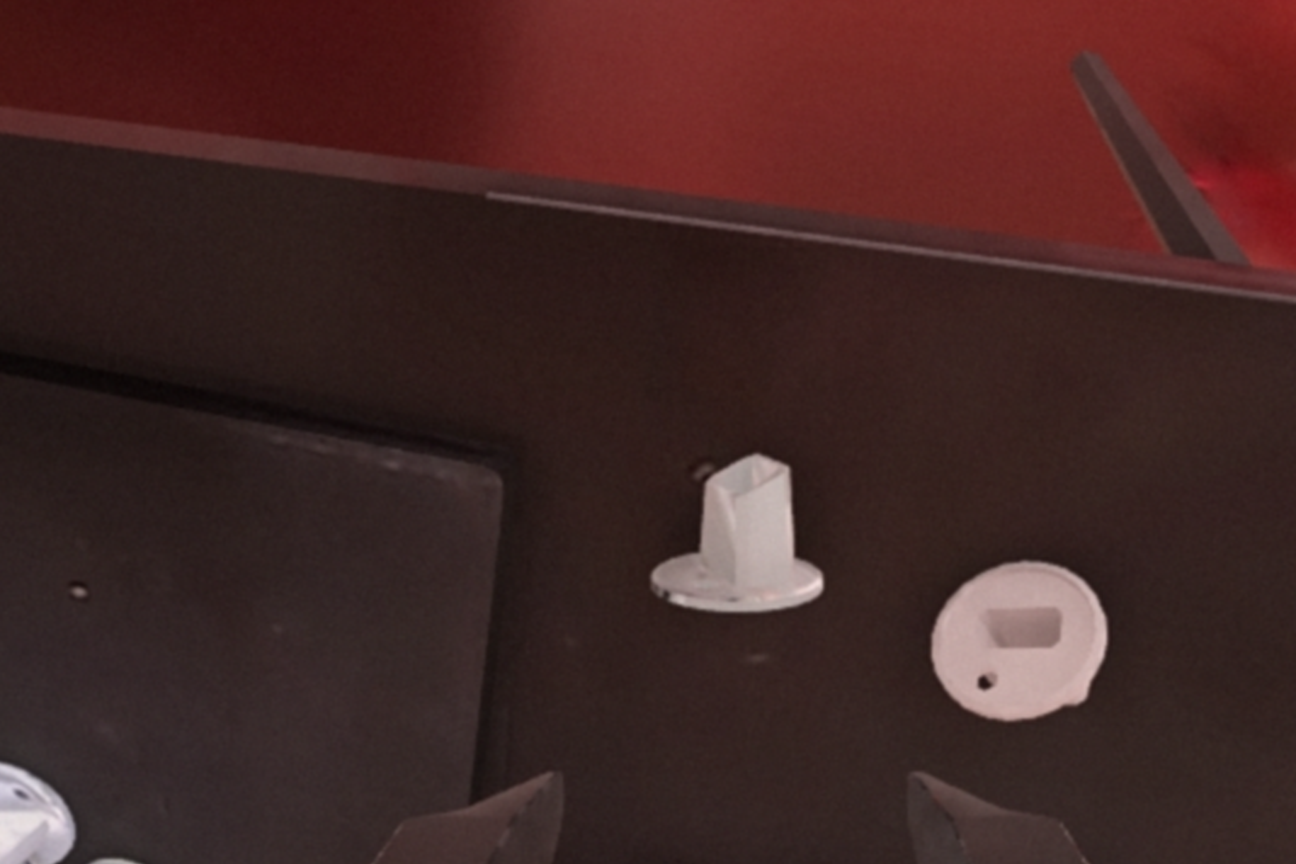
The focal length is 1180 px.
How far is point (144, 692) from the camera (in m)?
0.282
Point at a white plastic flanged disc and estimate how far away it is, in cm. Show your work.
Location: (1018, 607)
Edge pixels: (934, 667), (1104, 614)
Size in the image = √((1104 − 934)² + (667 − 614)²) = 178 px
True size ≈ 3.4 cm
Distance from the camera = focal length × true size / size in the image = 1180 × 3.4 / 178 = 22.5 cm
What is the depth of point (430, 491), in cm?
24.5
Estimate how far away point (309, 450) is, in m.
0.246
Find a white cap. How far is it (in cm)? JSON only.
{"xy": [753, 501], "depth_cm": 22.2}
